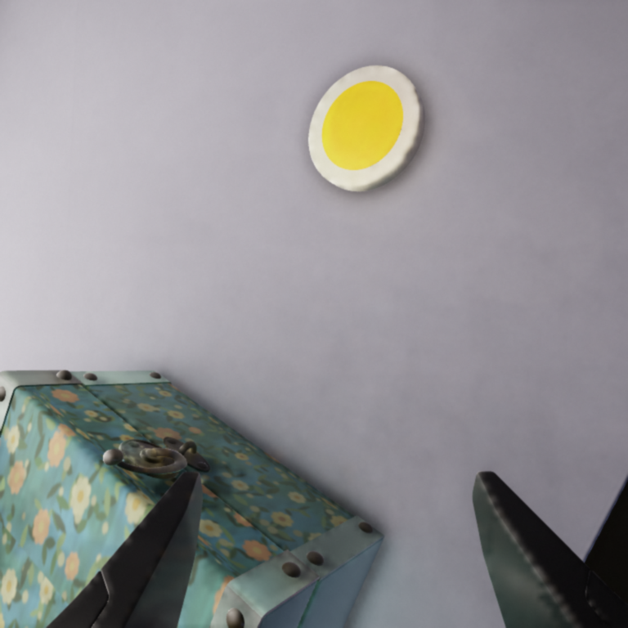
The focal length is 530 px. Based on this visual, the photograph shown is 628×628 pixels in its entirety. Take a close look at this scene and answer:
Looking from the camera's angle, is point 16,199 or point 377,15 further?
point 16,199

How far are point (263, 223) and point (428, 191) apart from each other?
0.09 metres

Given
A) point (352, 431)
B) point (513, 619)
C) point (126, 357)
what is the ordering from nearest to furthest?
point (513, 619)
point (352, 431)
point (126, 357)

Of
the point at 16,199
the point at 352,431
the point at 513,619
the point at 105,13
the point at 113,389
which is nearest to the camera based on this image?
the point at 513,619

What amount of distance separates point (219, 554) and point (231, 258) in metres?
0.16

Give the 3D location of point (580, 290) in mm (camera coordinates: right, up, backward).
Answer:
(99, 9, -196)

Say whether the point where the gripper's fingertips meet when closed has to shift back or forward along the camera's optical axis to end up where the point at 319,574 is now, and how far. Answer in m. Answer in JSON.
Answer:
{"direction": "forward", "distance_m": 0.042}

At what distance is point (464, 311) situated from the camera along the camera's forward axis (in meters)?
0.22

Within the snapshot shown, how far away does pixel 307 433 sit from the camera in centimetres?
25.2

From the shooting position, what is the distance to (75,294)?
35.3 centimetres

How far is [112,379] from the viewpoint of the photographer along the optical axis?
0.27 metres

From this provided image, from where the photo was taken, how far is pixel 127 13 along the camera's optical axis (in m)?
0.35

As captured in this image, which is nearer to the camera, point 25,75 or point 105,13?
point 105,13

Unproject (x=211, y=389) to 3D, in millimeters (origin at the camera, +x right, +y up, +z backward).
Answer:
(-55, -41, -285)

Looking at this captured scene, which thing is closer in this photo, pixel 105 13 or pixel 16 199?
pixel 105 13

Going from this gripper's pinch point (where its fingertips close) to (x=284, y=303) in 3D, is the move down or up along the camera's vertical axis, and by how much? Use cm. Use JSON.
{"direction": "up", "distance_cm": 5.1}

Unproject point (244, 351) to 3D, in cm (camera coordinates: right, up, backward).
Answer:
(-3.7, -1.9, -27.6)

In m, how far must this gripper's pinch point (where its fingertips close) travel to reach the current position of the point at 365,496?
0.10

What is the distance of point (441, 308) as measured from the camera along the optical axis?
0.732ft

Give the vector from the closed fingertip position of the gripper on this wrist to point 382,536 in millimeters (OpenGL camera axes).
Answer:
(23, -49, -84)

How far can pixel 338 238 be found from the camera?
0.25m

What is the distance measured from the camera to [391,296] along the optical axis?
0.23 metres

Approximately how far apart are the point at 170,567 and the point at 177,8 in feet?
1.07

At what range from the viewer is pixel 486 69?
0.728ft

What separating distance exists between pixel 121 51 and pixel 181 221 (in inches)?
5.39

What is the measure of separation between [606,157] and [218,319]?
19.4 centimetres

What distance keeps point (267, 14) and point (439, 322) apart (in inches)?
7.66
